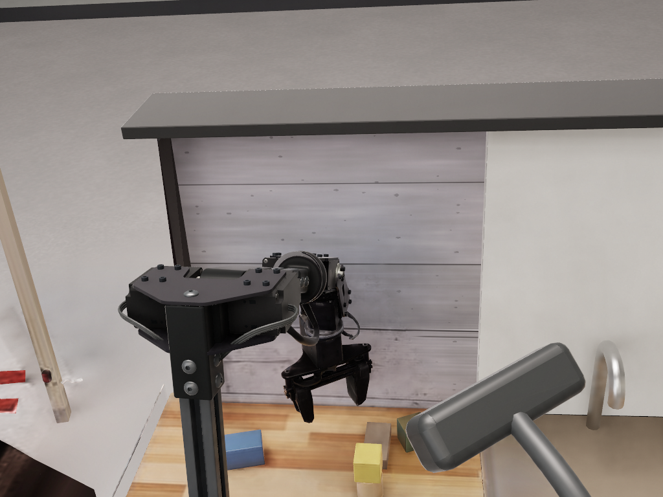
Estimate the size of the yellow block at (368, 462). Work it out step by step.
Physical span: about 4.0 cm
Endpoints: (367, 482), (369, 443)
Span in pixels = sqrt((369 - 367)^2 + (482 - 443)^2) = 39 px
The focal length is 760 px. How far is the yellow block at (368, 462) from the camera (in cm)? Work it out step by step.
Depth = focal length * physical span / span in pixels = 760 * 4.0 / 39 = 77.9 cm
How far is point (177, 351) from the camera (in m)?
0.450
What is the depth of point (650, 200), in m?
0.764
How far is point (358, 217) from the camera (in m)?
0.814
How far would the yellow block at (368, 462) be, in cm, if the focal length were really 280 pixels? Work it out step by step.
Depth = focal length * physical span / span in pixels = 280 * 4.0 / 39 = 28.7 cm
